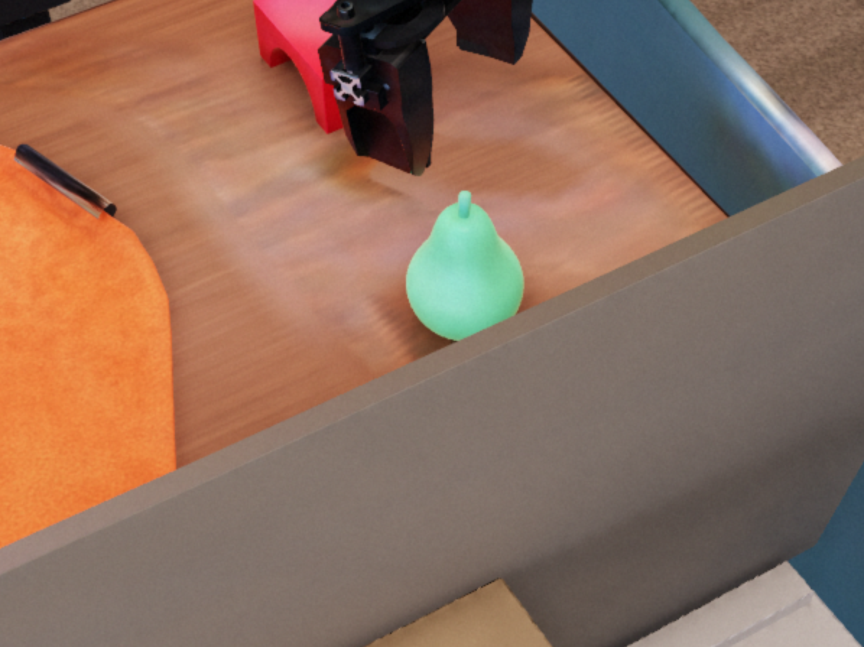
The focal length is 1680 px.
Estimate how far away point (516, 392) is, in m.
0.406
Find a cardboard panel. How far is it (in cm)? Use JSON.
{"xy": [460, 481], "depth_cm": 43.2}
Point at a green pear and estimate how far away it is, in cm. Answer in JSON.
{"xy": [455, 304], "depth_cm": 57.3}
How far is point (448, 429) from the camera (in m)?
0.403
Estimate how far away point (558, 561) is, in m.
0.522
